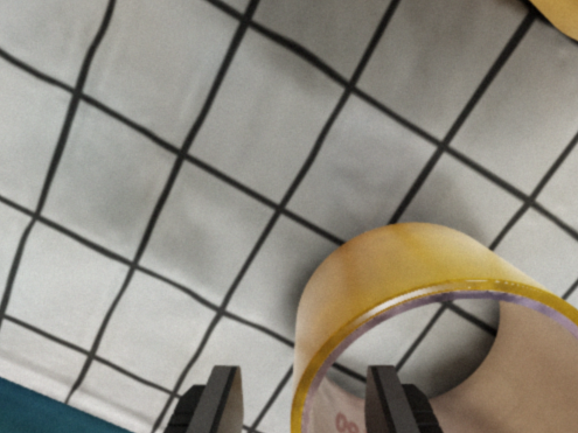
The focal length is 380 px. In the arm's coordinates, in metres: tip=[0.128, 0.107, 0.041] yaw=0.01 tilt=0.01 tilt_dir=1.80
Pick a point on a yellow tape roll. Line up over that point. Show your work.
Yellow tape roll: pixel (559, 360)
Where the gripper would land: (305, 318)
Offset right in the image ≈ 0.077 m
Offset up in the image ≈ 0.006 m, ignoring height (the point only appears below the landing spot because of the viewpoint)
Image right, in the arm's axes = (cos(yaw), sin(yaw)) = (cos(0.01), sin(0.01)) = (1.000, 0.010)
Image up, in the arm's axes = (-sin(yaw), cos(yaw)) = (-0.010, 1.000)
Move = offset right × image right + offset up × image up = 0.077 × (1.000, 0.010) + 0.006 × (-0.010, 1.000) = (0.077, 0.007) m
New position = tip + move = (0.128, 0.107) + (0.077, 0.007) = (0.205, 0.114) m
Distance to move = √(0.077² + 0.007²) = 0.077 m
Lined up before moving (within 0.02 m)? 0.077 ≥ 0.02, so no
